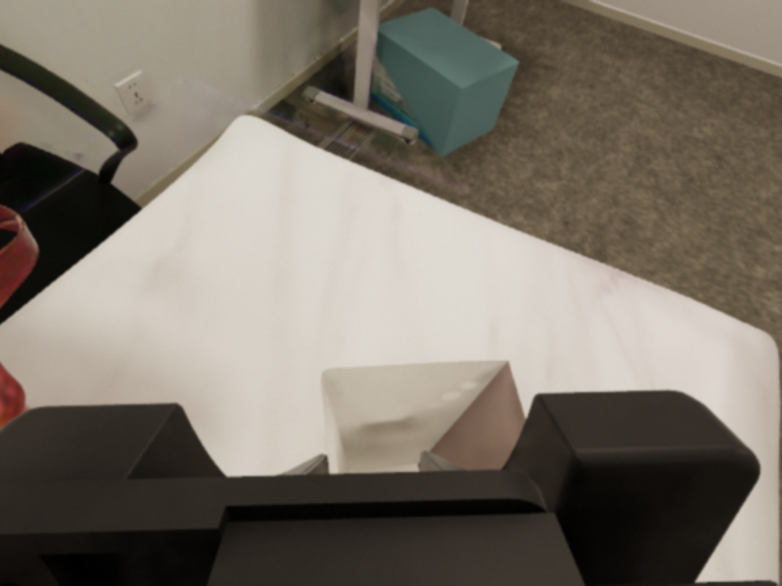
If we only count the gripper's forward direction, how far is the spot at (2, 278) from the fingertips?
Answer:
Close to 9.3 cm.
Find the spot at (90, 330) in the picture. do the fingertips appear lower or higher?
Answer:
The fingertips are lower in the picture.
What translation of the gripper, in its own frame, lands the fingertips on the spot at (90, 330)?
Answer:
Go 25.2 cm left, 7.2 cm down and 20.5 cm forward.
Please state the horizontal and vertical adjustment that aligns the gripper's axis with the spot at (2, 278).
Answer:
The alignment correction needed for the spot at (2, 278) in the gripper frame is 19.6 cm left and 3.3 cm up.
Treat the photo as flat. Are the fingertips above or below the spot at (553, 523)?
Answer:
The fingertips appear above the spot at (553, 523) in the photo.
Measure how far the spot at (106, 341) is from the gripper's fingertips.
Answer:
Something like 31.7 cm.
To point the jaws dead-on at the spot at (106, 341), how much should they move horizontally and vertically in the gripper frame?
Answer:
To line the gripper up with the spot at (106, 341) in its own frame, it should move 23.6 cm left and 7.9 cm down.
